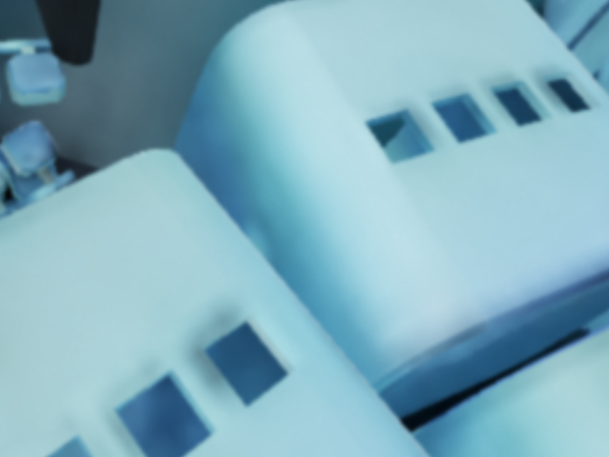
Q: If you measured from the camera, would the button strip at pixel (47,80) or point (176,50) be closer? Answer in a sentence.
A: That would be the button strip at pixel (47,80).
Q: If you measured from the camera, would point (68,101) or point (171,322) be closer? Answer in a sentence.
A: That would be point (171,322).
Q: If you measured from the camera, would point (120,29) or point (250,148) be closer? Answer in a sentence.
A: That would be point (250,148).
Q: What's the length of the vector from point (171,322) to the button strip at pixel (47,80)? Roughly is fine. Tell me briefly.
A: Close to 7 cm.
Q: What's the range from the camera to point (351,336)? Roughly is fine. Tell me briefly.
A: Roughly 12 cm.
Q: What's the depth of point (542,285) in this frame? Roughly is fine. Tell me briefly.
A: About 12 cm.
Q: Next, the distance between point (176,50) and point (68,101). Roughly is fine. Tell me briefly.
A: Roughly 4 cm in a straight line.
